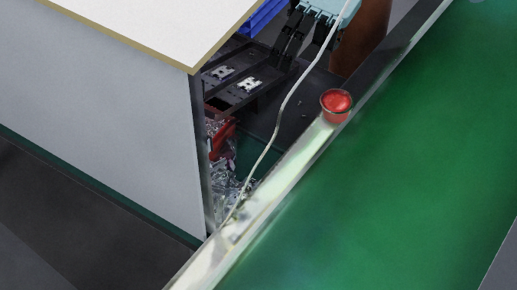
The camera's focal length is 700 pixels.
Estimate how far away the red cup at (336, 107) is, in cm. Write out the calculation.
Actual size ≈ 7.9 cm
Edge pixels: (336, 88), (336, 123)
Apparent size = 123 − 88 = 35 px
Depth = focal length × actual size / apparent size = 700 × 7.9 / 35 = 158.0 cm
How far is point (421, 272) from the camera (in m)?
1.337
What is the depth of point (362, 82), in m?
1.614
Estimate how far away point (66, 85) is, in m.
1.282
